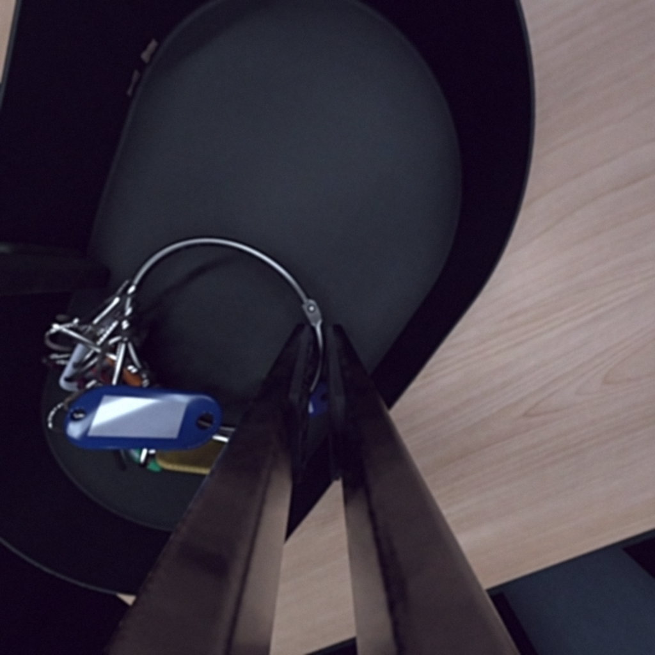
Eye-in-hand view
Need the farther of the surface at (279, 189) and the surface at (130, 462) from the camera.
the surface at (130, 462)
Depth estimate for the surface at (538, 245), please. Give it in mm.
98 millimetres
Find the distance between the surface at (244, 333) and the camera. Give it in mm.
104 millimetres
Please give distance of the surface at (244, 333) from the surface at (152, 143). Give it in mm.
87 millimetres
